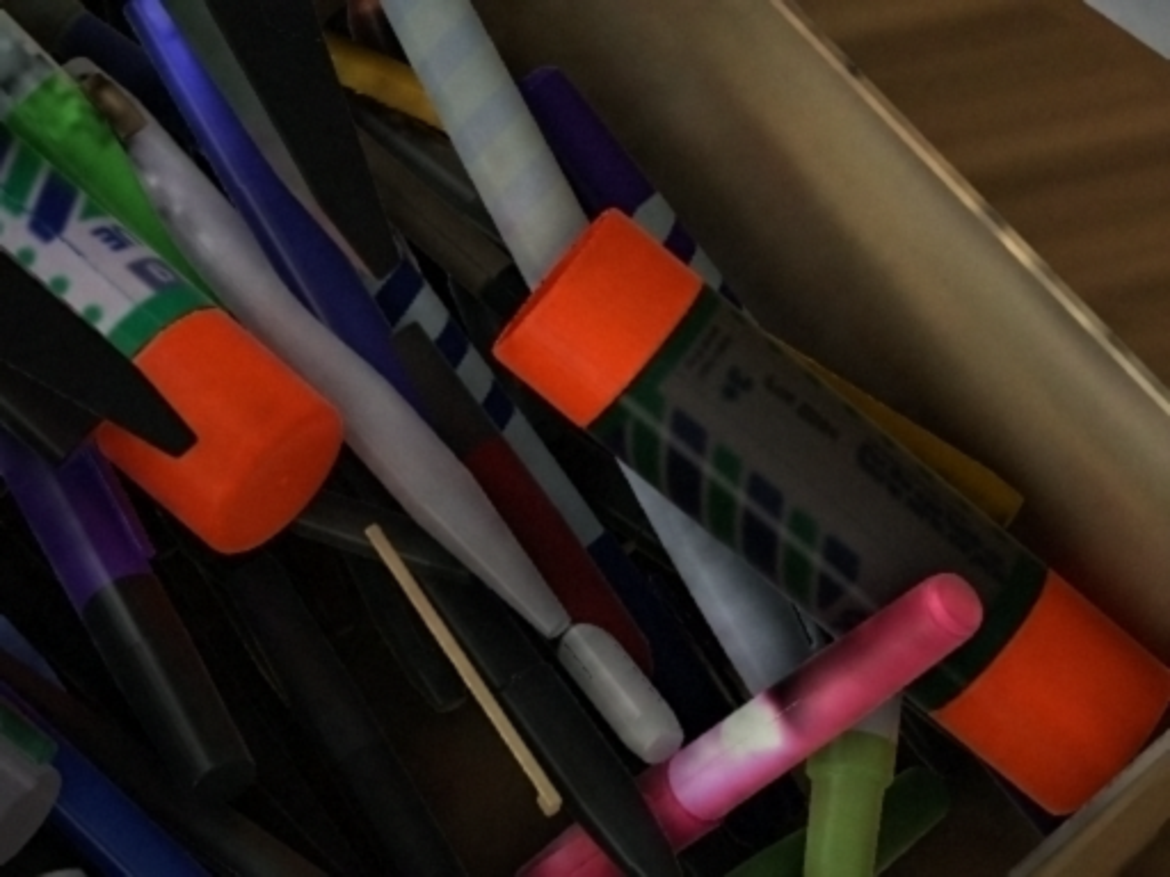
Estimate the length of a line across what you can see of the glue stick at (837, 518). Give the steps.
Actual size: about 2.6 cm
Edge pixels: (777, 591), (900, 443)
Size in the image = sqrt((900 - 777)^2 + (591 - 443)^2) = 192 px
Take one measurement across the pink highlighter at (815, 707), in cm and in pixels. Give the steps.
Actual size: about 1.1 cm
Edge pixels: (790, 671), (835, 737)
Size in the image = sqrt((835 - 790)^2 + (737 - 671)^2) = 80 px
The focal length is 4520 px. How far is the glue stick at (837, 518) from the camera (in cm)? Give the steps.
Distance = focal length * actual size / size in the image = 4520 * 2.6 / 192 = 61.2 cm
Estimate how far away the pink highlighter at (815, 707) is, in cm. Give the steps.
Distance = focal length * actual size / size in the image = 4520 * 1.1 / 80 = 62.1 cm
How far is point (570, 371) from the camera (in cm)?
60.2
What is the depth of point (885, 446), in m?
0.610
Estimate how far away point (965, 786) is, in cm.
66.3
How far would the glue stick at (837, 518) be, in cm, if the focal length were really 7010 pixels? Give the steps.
Distance = focal length * actual size / size in the image = 7010 * 2.6 / 192 = 94.9 cm
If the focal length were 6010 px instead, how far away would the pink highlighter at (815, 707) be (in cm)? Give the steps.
Distance = focal length * actual size / size in the image = 6010 * 1.1 / 80 = 82.6 cm
